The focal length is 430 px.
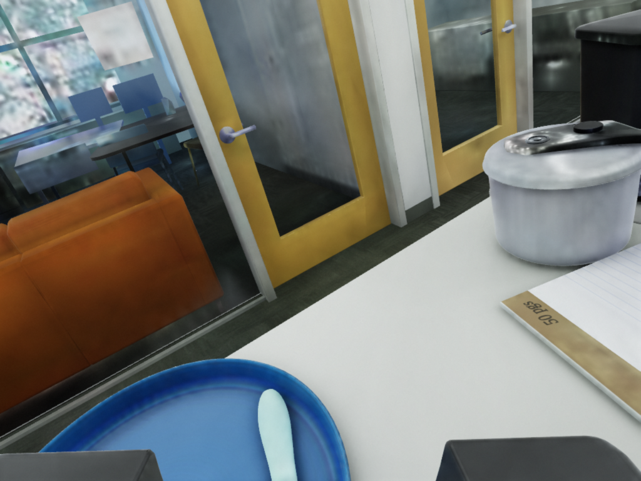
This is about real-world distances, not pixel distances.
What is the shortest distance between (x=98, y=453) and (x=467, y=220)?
1.582ft

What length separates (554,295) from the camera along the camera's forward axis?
0.343 metres

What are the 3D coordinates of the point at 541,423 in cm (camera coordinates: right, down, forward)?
(13.5, 11.2, 26.0)

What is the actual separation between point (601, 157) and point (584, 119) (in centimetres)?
17.5

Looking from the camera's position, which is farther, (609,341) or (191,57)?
(191,57)

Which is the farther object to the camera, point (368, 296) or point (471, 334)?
point (368, 296)

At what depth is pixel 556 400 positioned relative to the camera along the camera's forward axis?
0.271 meters

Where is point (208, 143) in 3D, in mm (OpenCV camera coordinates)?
(-502, -432, 1906)

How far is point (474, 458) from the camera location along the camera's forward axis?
4.6 cm

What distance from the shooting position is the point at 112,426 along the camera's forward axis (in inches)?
13.41

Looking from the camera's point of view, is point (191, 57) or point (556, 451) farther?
point (191, 57)

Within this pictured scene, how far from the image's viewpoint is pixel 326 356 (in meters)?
0.357

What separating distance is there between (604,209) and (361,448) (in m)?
0.264

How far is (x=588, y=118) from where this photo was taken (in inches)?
18.47

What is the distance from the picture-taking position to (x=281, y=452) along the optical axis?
27.3cm

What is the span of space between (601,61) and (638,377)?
31.6cm

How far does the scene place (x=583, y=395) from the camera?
10.60 inches
